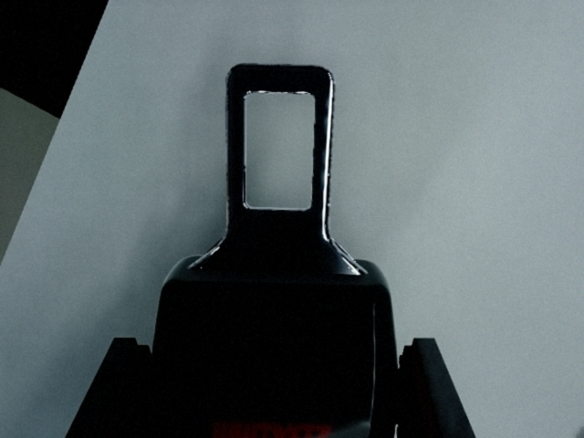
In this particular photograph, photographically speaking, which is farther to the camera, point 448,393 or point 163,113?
point 163,113

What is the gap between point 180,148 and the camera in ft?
0.431

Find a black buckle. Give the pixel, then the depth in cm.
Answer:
(323, 363), 8.3 cm

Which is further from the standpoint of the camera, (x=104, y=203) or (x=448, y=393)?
(x=104, y=203)

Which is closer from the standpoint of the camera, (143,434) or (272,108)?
(143,434)

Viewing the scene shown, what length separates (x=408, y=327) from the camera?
14.4 cm

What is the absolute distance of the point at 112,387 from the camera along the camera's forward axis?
86 mm

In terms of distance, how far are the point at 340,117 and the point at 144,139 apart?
0.189 feet

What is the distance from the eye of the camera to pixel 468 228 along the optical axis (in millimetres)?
136

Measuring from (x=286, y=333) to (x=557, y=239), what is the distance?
0.325ft

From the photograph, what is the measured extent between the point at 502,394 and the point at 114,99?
0.154m

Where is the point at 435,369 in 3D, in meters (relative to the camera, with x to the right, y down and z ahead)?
(0.029, 0.030, 0.089)

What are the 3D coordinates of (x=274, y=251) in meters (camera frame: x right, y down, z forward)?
(-0.004, 0.007, 0.092)

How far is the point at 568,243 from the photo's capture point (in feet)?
0.450

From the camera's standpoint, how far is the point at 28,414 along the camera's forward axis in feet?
0.497

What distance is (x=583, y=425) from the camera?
0.152 m

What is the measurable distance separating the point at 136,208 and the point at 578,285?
13.9 centimetres

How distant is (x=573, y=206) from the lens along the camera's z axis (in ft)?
0.442
